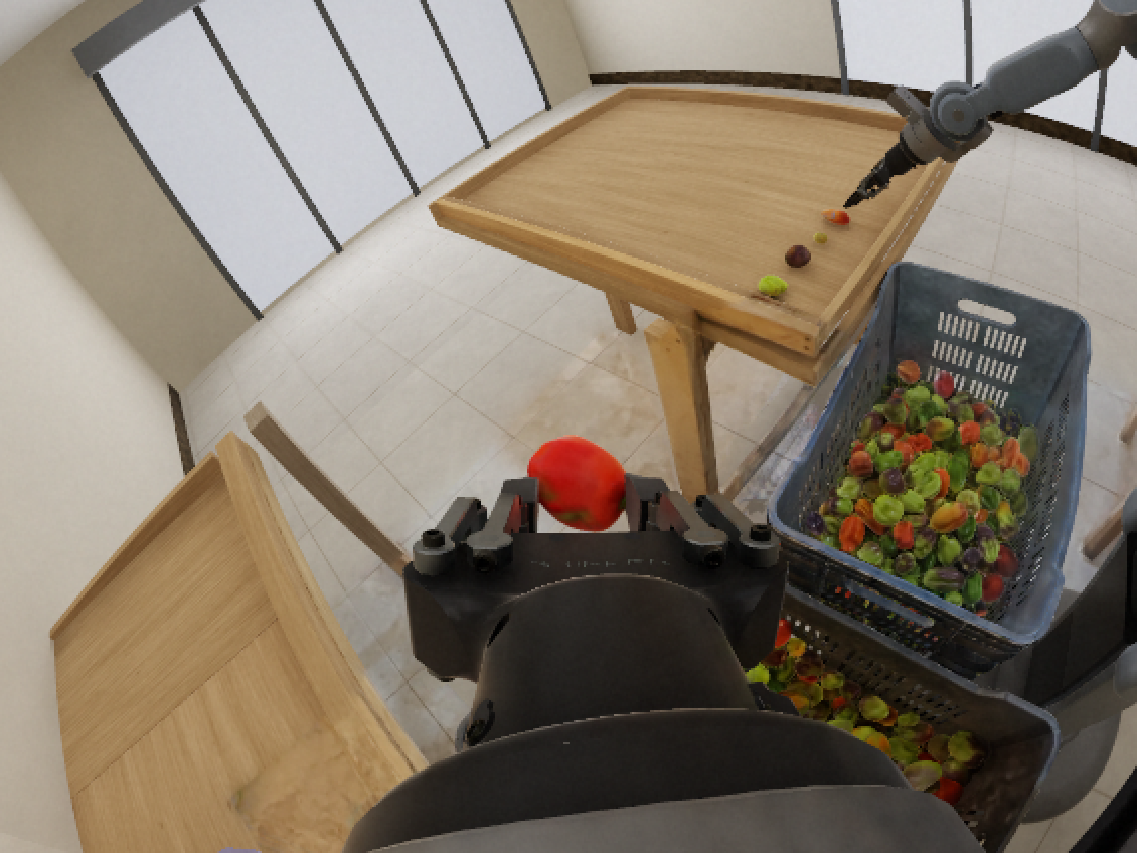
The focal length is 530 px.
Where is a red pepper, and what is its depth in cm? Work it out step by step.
Pixel: (598, 485)
Edge pixels: (533, 453), (623, 512)
Apparent size = √((623 - 533)² + (512 - 453)²) = 108 px
True size ≈ 4.5 cm
Distance = focal length · true size / apparent size = 530 · 4.5 / 108 = 22.1 cm
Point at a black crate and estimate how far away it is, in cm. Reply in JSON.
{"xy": [989, 711], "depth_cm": 33.6}
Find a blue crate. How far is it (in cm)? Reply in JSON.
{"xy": [1043, 389], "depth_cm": 65.7}
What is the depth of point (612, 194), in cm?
125.5
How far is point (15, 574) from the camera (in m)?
0.724
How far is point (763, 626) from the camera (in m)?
0.104
